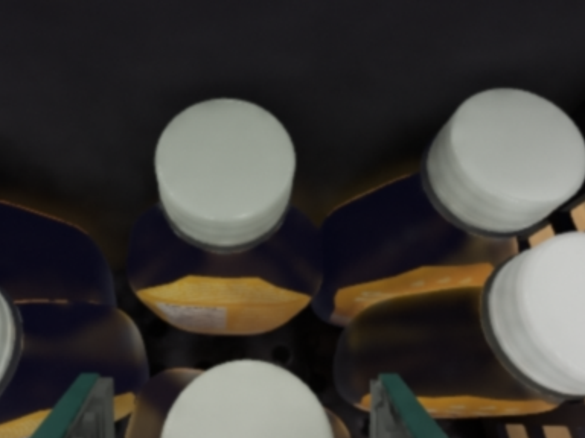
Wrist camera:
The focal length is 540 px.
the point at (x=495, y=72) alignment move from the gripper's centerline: 7.2 centimeters to the right, 8.1 centimeters up
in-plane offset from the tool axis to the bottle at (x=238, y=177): 0.0 centimeters to the left, 5.3 centimeters up
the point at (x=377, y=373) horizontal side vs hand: Right
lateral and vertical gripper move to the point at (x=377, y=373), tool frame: 4.8 centimeters to the right, 2.0 centimeters down
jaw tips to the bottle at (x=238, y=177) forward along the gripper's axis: 2.5 centimeters
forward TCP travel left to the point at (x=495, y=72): 4.3 centimeters
